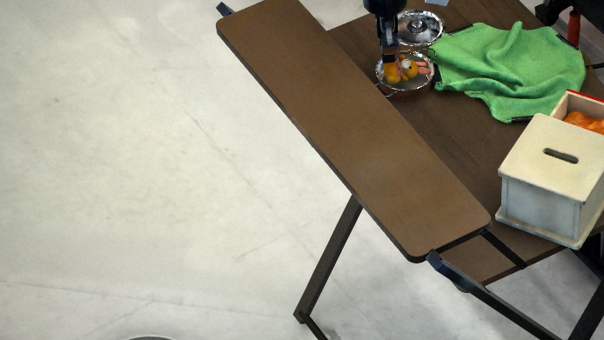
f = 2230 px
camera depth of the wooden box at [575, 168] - 3.48 meters
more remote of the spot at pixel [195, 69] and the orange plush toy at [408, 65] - the spot at pixel [195, 69]
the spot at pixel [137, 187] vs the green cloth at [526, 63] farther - the spot at pixel [137, 187]
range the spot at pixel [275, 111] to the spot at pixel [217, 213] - 0.31 meters
